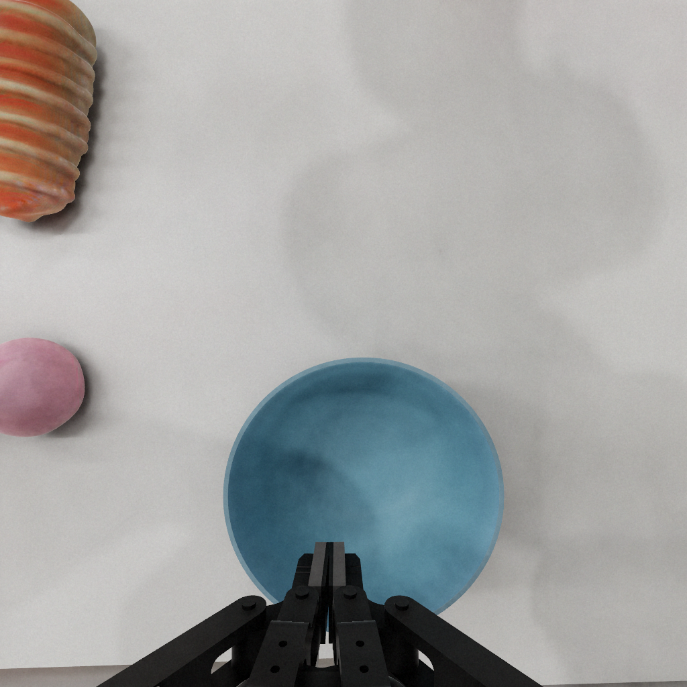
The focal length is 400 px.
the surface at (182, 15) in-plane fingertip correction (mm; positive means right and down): (-110, -341)
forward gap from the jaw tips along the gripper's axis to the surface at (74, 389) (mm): 90
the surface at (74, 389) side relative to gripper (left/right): left
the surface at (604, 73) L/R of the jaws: right
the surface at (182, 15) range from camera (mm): 290
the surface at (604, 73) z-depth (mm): 289
